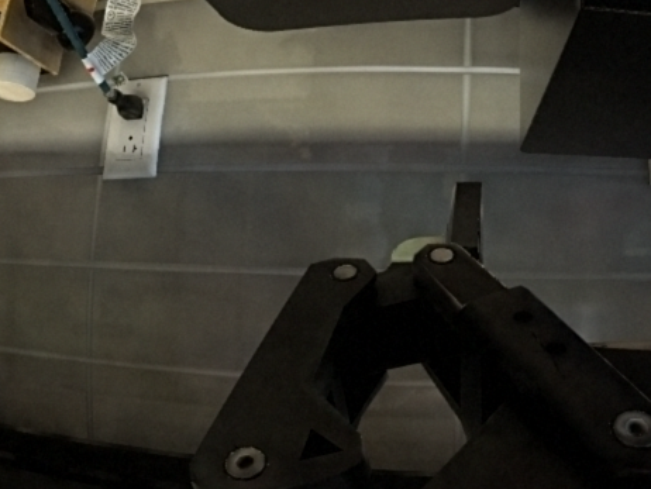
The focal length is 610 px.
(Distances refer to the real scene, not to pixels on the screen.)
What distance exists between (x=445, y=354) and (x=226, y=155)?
0.54 metres

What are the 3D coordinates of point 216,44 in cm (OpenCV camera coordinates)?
(-13.0, -22.0, 65.3)

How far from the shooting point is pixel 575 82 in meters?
0.29

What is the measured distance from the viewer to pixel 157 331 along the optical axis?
0.63 metres

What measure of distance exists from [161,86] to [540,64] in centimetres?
45.5

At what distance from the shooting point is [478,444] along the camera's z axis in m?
0.08

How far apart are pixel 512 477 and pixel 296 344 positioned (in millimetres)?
40

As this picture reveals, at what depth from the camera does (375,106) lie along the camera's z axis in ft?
1.98

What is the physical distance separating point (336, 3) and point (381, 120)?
17.1 cm

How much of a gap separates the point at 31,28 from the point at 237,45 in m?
0.24

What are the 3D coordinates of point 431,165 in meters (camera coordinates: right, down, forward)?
(0.103, -0.077, 0.583)

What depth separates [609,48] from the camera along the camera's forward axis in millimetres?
247

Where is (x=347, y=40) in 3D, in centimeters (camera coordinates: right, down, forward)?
(1.7, -21.5, 62.0)

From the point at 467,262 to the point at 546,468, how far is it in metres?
0.05

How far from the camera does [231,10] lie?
471 mm

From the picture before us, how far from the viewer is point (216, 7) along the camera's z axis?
467 millimetres

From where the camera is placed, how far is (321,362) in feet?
0.31

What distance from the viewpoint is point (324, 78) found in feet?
2.03
